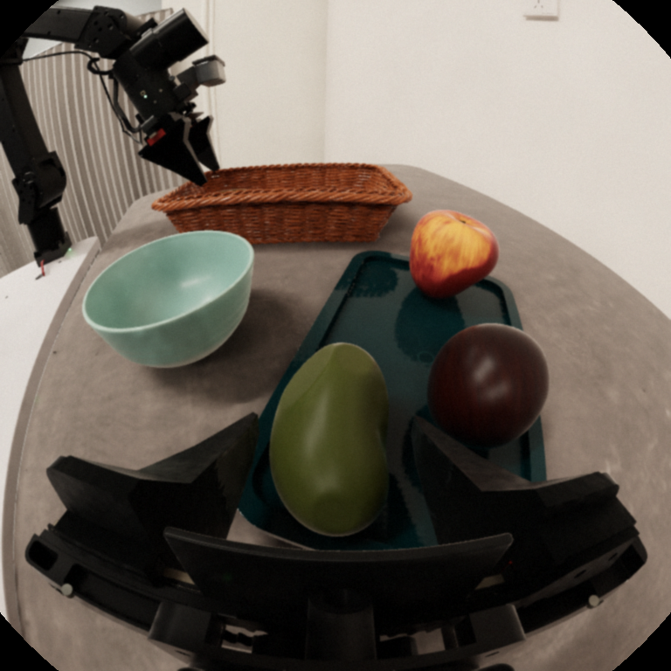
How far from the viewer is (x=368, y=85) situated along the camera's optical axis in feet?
2.746

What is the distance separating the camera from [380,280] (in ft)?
0.886

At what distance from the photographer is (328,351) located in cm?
12.4

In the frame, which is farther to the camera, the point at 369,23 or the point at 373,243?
the point at 369,23

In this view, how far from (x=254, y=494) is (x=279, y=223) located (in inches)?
10.49

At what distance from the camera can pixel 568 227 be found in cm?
43.0

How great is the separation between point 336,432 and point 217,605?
65 mm

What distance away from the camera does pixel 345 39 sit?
82.3 cm

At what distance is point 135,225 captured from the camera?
1.330ft

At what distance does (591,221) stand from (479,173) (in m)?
0.306

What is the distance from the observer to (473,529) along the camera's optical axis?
68mm

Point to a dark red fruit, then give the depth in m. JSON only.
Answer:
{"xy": [478, 369], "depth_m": 0.112}

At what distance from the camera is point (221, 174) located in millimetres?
400

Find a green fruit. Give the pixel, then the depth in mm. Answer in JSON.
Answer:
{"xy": [351, 430], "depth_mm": 98}

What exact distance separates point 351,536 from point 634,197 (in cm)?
60.4

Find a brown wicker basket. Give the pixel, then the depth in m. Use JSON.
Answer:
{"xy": [277, 196], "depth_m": 0.266}

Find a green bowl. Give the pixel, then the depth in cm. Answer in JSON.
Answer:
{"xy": [200, 293], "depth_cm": 22.8}

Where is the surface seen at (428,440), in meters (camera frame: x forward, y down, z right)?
(0.103, 0.039, 0.035)

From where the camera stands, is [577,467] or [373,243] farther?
[373,243]

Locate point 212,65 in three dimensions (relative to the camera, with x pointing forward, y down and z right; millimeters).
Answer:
(209, -288, -131)

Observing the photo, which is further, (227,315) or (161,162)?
(161,162)
